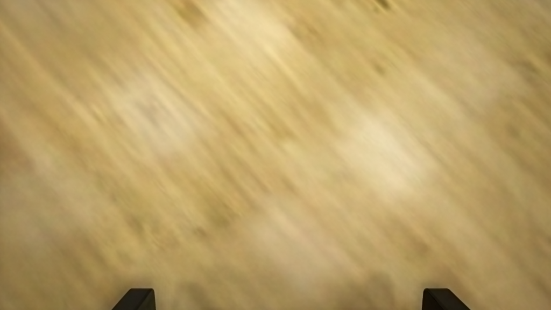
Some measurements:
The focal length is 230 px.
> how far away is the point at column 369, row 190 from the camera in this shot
9.4 cm
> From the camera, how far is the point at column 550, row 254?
9.4 cm
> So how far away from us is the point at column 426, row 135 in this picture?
9.7 cm
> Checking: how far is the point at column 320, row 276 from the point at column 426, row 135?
7.3 cm
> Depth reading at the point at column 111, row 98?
9.5 cm
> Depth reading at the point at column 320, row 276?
9.0 cm
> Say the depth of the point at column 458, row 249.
9.3 cm
